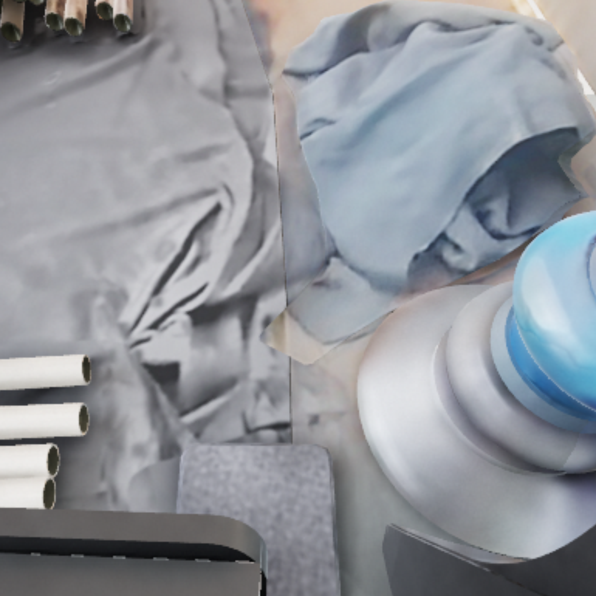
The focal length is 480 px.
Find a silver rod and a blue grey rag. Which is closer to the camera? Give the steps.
Silver rod: at (8, 463), depth ≈ 17.6 cm
Blue grey rag: at (390, 163), depth ≈ 24.1 cm
Compare the depths: 17.6 < 24.1
Answer: silver rod
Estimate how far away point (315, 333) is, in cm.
22.3
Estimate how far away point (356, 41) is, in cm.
29.0
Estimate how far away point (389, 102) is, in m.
0.25
